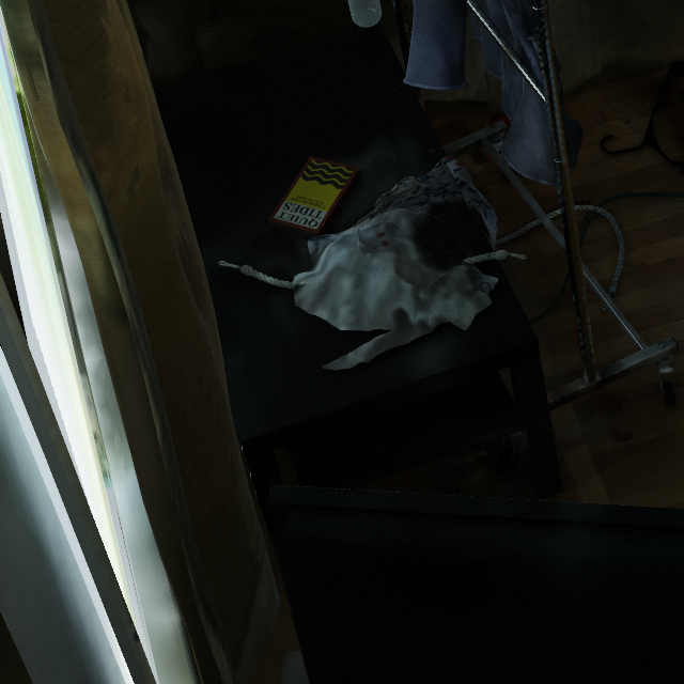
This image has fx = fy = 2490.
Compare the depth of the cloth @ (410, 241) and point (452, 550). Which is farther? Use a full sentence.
In this photo, of the cloth @ (410, 241) and point (452, 550), the more distant one is the cloth @ (410, 241).
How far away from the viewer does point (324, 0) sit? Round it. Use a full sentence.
The camera sees point (324, 0) at a depth of 17 feet.
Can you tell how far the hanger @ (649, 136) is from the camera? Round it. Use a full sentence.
The range from the camera to the hanger @ (649, 136) is 17 feet.
